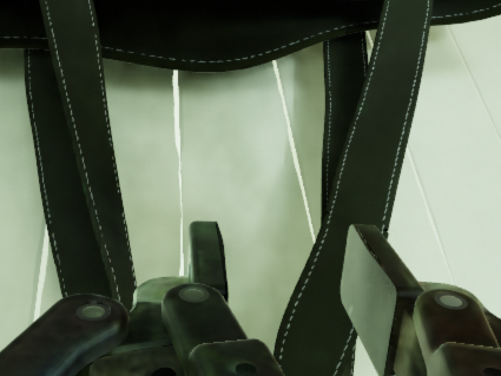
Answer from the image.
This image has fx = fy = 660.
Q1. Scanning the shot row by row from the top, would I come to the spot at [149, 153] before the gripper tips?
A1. yes

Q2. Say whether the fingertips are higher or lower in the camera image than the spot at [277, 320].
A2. higher

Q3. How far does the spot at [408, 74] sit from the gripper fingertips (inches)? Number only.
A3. 9.8

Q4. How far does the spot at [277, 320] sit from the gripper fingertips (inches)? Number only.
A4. 7.8

